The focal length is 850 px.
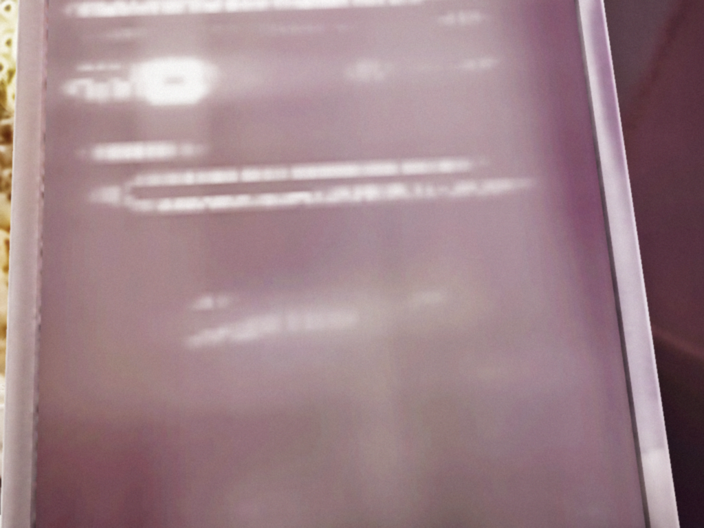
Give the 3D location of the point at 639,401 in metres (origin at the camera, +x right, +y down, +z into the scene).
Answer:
(0.036, 0.017, 0.105)

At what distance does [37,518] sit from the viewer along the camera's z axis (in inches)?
3.94

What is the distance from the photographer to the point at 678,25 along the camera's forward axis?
0.180 m

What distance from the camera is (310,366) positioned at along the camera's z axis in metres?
0.105

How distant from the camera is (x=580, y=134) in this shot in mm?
114

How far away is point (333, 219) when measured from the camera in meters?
0.110

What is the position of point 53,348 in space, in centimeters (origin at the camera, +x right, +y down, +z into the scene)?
(-3.7, 1.1, 10.5)

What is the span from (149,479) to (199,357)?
0.016 m

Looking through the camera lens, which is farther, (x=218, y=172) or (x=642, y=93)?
(x=642, y=93)

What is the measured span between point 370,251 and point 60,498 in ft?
0.158

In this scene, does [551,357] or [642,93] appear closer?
[551,357]

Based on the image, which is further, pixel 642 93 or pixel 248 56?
pixel 642 93

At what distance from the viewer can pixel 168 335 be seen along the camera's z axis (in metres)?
0.106

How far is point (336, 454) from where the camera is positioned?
10.3 cm

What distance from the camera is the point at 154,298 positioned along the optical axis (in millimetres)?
107

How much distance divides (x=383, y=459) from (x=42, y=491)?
4.1cm

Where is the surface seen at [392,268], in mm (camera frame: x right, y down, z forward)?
(5, 1, 109)

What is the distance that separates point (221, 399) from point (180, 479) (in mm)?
11

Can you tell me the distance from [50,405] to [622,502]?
70 millimetres

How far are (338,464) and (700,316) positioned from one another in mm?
94

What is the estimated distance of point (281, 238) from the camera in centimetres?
10.9
